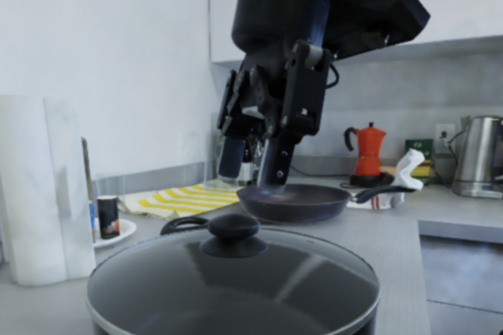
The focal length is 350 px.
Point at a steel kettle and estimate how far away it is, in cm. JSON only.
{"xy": [491, 177], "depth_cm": 113.1}
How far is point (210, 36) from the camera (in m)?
1.415
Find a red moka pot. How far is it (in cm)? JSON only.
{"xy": [371, 148], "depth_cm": 135.3}
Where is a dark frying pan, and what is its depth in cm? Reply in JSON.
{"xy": [267, 206], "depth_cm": 83.4}
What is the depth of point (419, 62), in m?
1.385
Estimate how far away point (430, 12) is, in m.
1.077
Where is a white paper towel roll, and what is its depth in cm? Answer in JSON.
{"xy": [46, 146], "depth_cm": 50.4}
